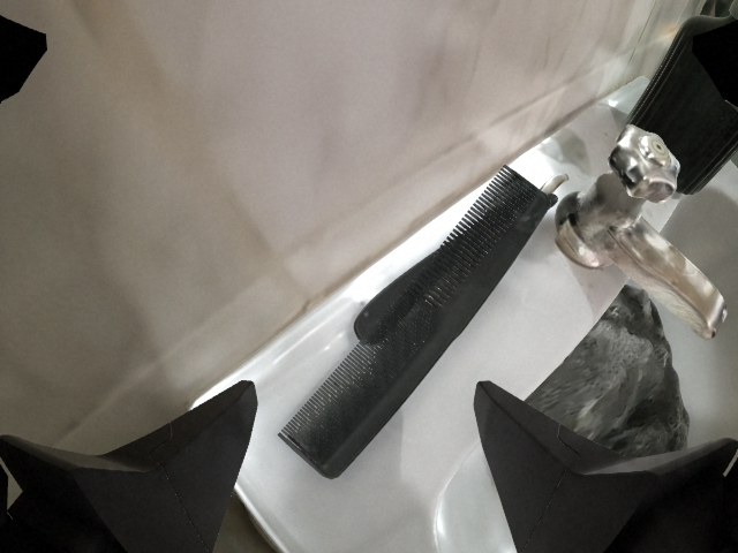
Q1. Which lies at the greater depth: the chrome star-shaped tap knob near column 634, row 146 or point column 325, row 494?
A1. point column 325, row 494

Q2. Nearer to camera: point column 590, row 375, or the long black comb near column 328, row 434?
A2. the long black comb near column 328, row 434

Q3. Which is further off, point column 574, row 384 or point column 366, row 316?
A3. point column 574, row 384

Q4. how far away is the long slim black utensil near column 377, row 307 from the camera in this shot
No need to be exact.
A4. around 15 centimeters

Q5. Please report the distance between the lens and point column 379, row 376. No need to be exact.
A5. around 14 centimeters

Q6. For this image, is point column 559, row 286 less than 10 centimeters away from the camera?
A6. no

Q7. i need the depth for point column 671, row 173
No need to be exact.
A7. around 10 centimeters

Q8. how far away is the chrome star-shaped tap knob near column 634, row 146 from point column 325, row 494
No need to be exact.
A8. around 19 centimeters

